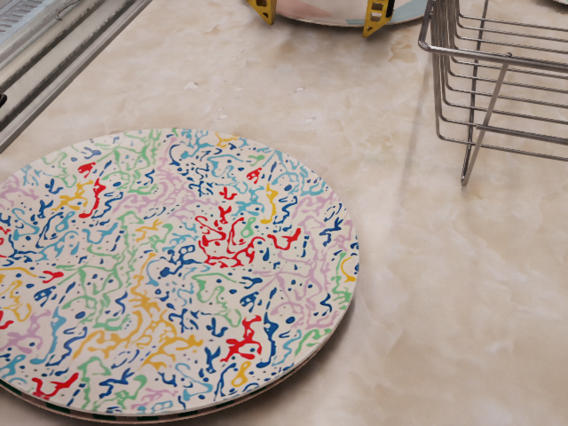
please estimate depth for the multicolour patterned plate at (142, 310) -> approx. 40.9 centimetres
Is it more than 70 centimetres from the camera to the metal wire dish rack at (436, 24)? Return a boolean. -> false
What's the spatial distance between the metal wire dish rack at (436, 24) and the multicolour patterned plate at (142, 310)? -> approx. 29.0 centimetres
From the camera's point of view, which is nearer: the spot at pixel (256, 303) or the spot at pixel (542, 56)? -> the spot at pixel (256, 303)
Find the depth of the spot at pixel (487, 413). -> approx. 38.0 centimetres
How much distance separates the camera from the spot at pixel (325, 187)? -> approx. 49.1 centimetres
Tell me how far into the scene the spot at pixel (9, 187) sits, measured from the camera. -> approx. 47.7 centimetres
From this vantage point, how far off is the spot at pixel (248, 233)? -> approx. 46.4 centimetres
